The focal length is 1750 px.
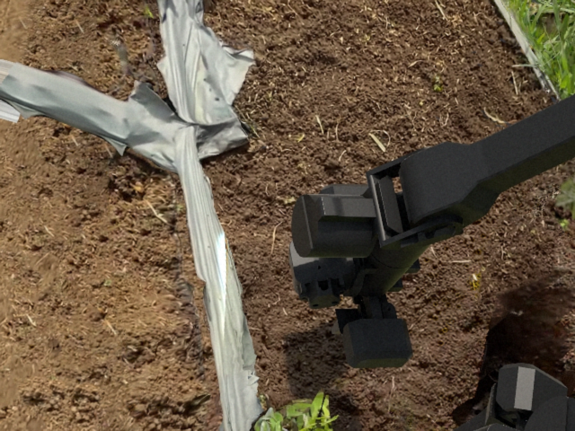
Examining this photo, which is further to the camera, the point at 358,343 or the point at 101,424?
the point at 101,424

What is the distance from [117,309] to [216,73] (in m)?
0.298

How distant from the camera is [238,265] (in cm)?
185.3

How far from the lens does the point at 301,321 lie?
1.841 meters

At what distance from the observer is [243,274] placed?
1.840 metres

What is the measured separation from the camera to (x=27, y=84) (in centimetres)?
194.1

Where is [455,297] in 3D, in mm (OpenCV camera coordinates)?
(177, 86, 1835)

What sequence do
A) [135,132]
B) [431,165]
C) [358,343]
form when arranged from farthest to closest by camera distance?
[135,132], [358,343], [431,165]

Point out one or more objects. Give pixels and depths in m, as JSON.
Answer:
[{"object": "torn grey plastic mulch", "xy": [184, 116], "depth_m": 1.917}]

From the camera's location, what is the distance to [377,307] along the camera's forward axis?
5.461 feet

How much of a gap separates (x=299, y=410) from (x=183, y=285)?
192 millimetres

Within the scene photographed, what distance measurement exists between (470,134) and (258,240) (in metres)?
0.265

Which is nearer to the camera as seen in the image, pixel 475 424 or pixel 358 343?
pixel 475 424

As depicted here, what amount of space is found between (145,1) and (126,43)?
0.059 metres

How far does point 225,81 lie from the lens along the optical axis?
76.63 inches

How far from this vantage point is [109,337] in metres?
1.826

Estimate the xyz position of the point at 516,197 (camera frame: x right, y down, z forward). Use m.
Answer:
(0.248, -0.019, 1.894)

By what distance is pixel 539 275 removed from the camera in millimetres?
1855
